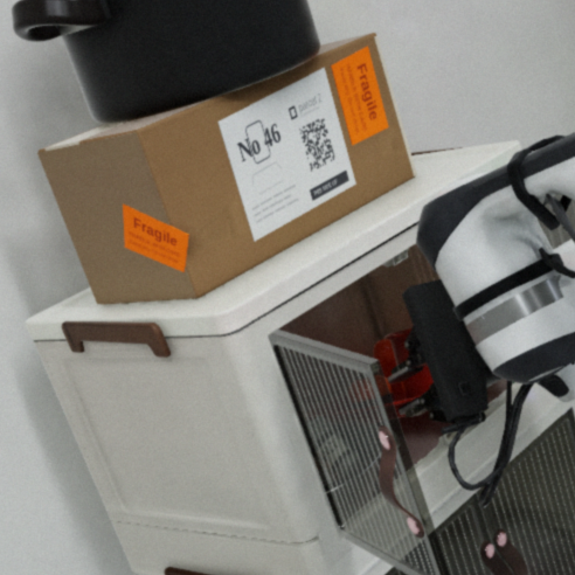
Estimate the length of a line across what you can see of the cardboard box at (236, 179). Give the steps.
True size: about 35.9 cm
Edge pixels: (71, 240), (400, 120)
Size in the image = sqrt((400 - 71)^2 + (240 - 120)^2) = 350 px
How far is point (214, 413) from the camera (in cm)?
111.2
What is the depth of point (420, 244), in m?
1.079
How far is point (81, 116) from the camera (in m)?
1.327
